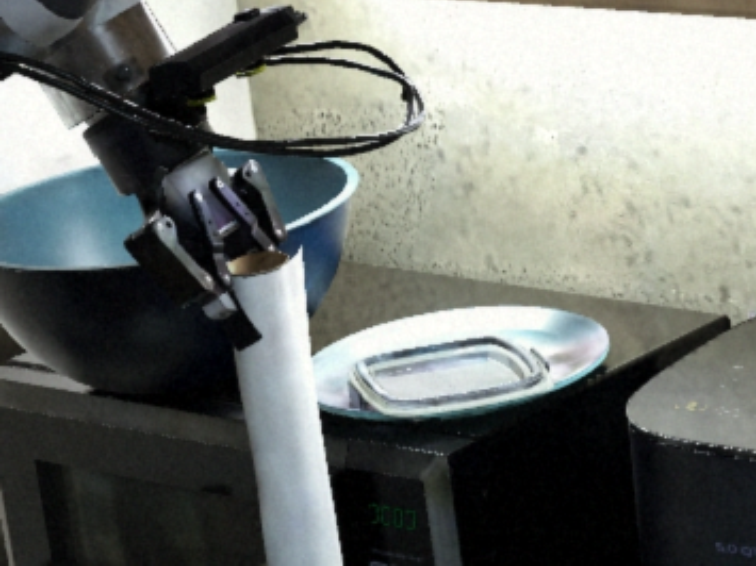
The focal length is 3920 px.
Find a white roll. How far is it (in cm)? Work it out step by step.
Pixel: (269, 275)
Endpoints: (245, 415), (317, 406)
Size in the image = √((317 - 245)² + (415 - 406)²) = 73 px
Actual size ≈ 4.8 cm
Distance from the camera = focal length · actual size / size in the image = 3920 · 4.8 / 73 = 257.8 cm
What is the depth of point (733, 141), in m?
2.871
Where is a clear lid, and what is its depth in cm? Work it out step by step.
Pixel: (499, 373)
Endpoints: (349, 392), (547, 359)
Size in the image = √((547 - 349)² + (392 - 359)²) = 201 px
Actual size ≈ 14.0 cm
Distance from the camera = focal length · actual size / size in the image = 3920 · 14.0 / 201 = 273.0 cm
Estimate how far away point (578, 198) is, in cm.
298.3
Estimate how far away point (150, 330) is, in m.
2.736
